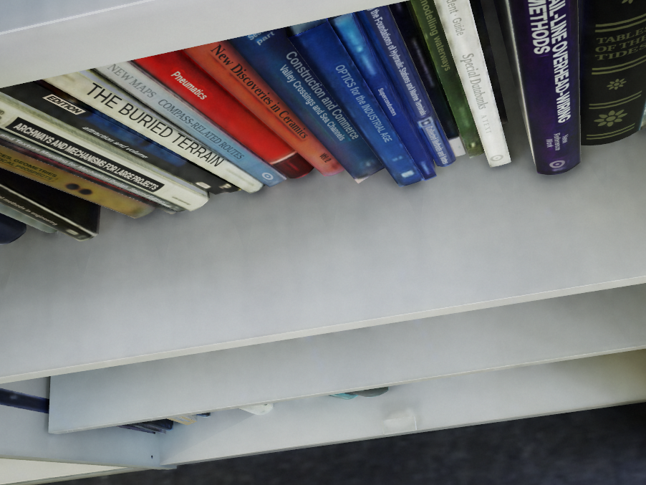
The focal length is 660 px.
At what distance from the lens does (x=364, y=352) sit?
34.68 inches

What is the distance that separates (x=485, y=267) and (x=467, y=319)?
1.108 ft

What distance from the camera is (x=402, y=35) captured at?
427 mm

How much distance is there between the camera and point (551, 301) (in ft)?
2.806

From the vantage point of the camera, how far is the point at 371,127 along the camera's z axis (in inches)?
19.16

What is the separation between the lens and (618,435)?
120.8cm

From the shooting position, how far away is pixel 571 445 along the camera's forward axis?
3.994ft

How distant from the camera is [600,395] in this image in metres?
1.163

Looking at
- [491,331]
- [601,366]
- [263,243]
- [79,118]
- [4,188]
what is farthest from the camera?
[601,366]

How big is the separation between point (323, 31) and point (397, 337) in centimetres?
56.4

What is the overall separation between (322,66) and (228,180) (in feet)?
0.648

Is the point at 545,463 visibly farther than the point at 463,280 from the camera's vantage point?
Yes

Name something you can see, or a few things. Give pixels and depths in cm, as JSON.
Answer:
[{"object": "dark purple book", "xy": [545, 104], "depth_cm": 45.5}, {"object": "blue book", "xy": [357, 96], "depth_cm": 44.7}, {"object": "white book", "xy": [454, 1], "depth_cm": 37.7}]

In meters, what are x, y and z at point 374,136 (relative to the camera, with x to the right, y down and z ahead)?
(0.039, -0.080, 0.498)

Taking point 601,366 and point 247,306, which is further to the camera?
point 601,366

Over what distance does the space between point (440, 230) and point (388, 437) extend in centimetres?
82.1

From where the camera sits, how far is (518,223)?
55.4 centimetres

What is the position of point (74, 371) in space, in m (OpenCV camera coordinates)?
(-0.225, 0.117, 0.603)
